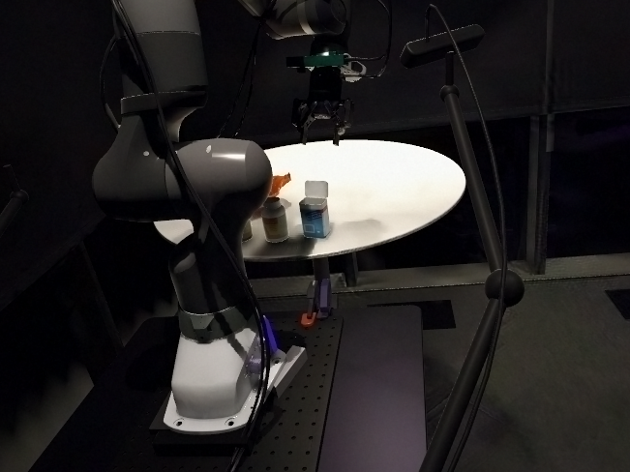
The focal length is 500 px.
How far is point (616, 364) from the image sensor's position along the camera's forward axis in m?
2.042

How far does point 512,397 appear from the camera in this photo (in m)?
1.983

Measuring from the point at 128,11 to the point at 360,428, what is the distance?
649mm

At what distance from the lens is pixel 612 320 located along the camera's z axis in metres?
2.277

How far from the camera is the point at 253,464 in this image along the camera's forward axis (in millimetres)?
709

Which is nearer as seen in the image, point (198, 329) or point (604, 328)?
point (198, 329)

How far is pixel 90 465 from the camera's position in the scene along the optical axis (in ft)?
2.550

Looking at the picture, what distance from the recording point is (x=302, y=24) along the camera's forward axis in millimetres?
1043

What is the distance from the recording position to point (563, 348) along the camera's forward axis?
2.170 m

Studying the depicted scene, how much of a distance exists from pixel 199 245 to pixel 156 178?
0.108 meters

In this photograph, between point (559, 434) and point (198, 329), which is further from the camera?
point (559, 434)

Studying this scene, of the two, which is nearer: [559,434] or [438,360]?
[559,434]

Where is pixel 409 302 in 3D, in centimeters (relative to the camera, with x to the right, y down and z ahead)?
(50.5, 34.9, 265.4)

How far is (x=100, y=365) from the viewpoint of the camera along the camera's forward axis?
2085 mm

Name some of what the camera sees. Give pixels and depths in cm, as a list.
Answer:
- white bottle [276,226]: 114.1 cm

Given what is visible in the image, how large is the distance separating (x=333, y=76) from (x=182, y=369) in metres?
0.688

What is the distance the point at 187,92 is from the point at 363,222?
2.078ft

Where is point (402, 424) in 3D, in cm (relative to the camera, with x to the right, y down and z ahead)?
(12.8, 27.5, 74.1)
